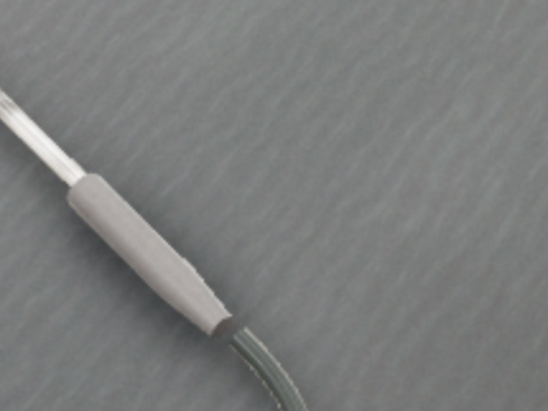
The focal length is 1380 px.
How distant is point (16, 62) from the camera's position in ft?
0.739

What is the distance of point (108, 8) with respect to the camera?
0.774 ft

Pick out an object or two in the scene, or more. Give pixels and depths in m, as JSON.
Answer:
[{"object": "thin metal rod", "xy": [133, 248], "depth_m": 0.194}]

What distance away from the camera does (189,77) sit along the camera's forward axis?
22.6cm

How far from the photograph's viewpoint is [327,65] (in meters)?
0.231

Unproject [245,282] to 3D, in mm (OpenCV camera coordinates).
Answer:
(-4, 11, 198)

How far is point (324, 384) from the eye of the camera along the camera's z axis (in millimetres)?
187

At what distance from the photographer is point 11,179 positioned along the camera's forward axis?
208 mm

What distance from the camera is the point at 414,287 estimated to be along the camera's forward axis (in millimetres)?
200

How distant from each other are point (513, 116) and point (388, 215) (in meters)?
0.032

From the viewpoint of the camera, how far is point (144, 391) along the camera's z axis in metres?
0.184

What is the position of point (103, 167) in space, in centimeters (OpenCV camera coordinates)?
(-2.6, -0.6, 21.1)

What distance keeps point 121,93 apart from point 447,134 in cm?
5.3
